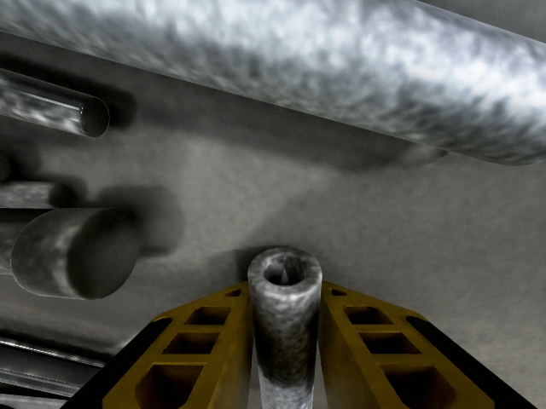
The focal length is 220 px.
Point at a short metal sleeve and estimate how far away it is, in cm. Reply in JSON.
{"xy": [289, 380], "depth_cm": 7.9}
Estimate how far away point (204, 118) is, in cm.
6.6
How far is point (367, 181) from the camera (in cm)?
7.4
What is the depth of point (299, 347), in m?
0.072
